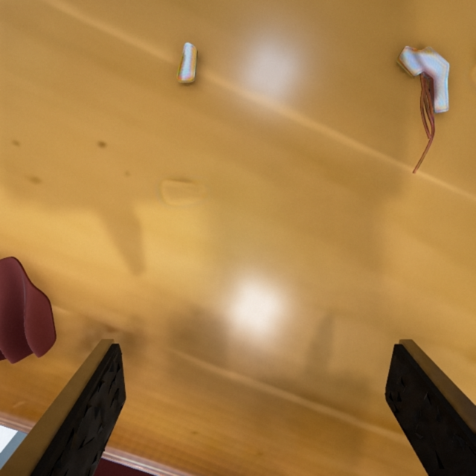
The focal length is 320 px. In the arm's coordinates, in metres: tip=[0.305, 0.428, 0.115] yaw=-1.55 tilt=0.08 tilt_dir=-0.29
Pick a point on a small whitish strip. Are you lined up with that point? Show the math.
Small whitish strip: at (187, 56)
Going straight down, the gripper lands at: (247, 300)
Gap right in the picture ≈ -0.025 m
Gap up in the picture ≈ 0.110 m
Picture right, in the arm's axes = (cos(yaw), sin(yaw)) = (cos(-1.55), sin(-1.55)) = (0.021, -1.000)
Picture up, in the arm's axes = (-sin(yaw), cos(yaw)) = (1.000, 0.021)
Move = gap right · picture right + gap up · picture up = -0.025 · (0.021, -1.000) + 0.110 · (1.000, 0.021) = (0.109, 0.027) m
Goal = tip + move = (0.305, 0.428) + (0.109, 0.027) = (0.414, 0.455) m
Distance to move = √(0.109² + 0.027²) = 0.112 m
Lined up (within 0.02 m)? 0.112 ≥ 0.02, so no
